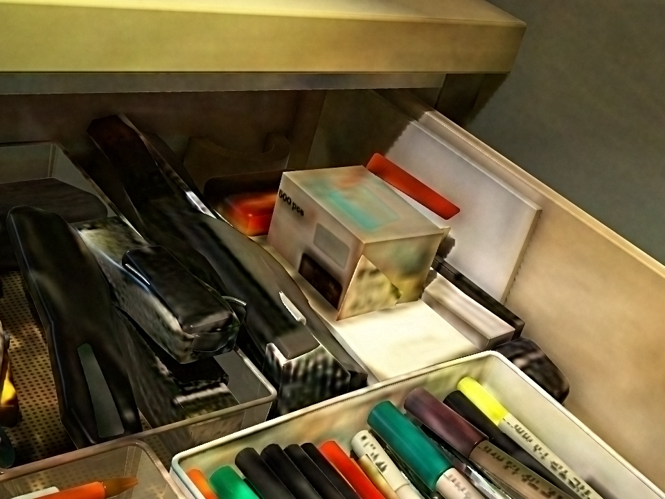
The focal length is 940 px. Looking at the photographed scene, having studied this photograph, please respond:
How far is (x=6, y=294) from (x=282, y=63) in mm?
219

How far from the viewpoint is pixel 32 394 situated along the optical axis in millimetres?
507

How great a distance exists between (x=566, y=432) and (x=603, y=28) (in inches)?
10.40

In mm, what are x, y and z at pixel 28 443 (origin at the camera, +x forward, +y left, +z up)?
(476, 154, -98)

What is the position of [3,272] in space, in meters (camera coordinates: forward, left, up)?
(0.593, 0.207, -0.014)

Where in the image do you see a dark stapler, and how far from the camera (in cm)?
(91, 324), 50.8 cm

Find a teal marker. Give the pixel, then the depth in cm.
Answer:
[391,428], 48.9 cm

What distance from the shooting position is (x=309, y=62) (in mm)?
554

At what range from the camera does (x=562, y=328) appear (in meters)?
0.590

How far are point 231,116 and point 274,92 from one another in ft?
0.137

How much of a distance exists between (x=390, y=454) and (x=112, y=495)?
16.0 cm

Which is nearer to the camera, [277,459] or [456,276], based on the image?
[277,459]

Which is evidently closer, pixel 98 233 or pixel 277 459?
pixel 277 459

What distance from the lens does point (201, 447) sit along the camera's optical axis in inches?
17.21

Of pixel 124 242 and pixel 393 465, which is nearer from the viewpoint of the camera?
pixel 393 465

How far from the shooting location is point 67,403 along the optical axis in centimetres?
46.6

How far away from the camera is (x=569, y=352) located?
588 mm

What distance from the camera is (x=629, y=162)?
604 millimetres

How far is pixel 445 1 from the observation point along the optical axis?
64.7cm
